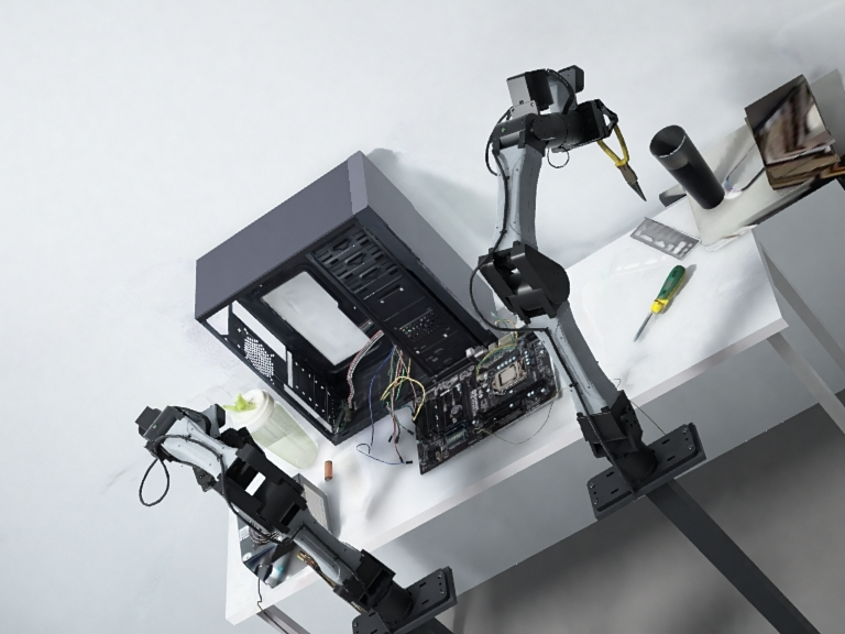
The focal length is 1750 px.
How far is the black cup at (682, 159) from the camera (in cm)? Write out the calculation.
Actual size ≈ 17.3 cm
Edges: (658, 131), (720, 203)
Apparent size = sqrt((720 - 658)^2 + (203 - 131)^2) = 95 px
Distance = focal length * actual size / apparent size = 1750 * 17.3 / 95 = 318.7 cm
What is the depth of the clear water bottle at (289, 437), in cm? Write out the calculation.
Actual size ≈ 7.4 cm
Edges: (276, 454), (300, 425)
Apparent size = sqrt((300 - 276)^2 + (454 - 425)^2) = 38 px
Distance = focal length * actual size / apparent size = 1750 * 7.4 / 38 = 340.8 cm
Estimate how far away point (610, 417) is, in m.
2.794
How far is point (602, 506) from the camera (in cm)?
288.8
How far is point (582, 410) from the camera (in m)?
2.816
